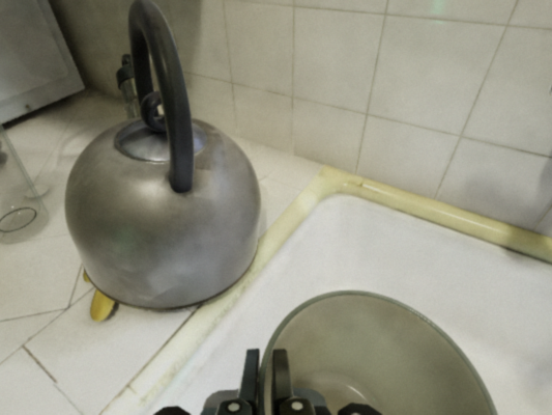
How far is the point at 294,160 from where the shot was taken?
0.49 meters

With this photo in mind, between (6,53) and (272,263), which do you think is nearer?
(272,263)

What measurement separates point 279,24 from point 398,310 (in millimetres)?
369

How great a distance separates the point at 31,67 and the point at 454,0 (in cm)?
69.8

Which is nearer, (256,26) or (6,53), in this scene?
(256,26)

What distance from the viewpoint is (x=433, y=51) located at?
32.2cm

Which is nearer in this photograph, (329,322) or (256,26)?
(329,322)

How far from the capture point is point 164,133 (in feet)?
0.86

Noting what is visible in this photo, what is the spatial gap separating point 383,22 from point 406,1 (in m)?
0.03

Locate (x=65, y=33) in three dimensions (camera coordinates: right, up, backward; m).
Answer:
(-0.447, 0.368, -0.656)

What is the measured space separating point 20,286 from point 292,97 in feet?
1.30

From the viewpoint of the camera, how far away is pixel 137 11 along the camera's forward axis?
202mm

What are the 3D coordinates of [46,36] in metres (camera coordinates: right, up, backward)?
(-0.441, 0.327, -0.592)

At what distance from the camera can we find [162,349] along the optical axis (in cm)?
27.9

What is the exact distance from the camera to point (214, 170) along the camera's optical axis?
0.858ft

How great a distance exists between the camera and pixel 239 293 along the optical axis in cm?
33.6

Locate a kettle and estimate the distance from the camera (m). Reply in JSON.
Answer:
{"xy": [133, 213], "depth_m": 0.234}

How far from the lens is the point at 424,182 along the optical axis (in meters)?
0.41
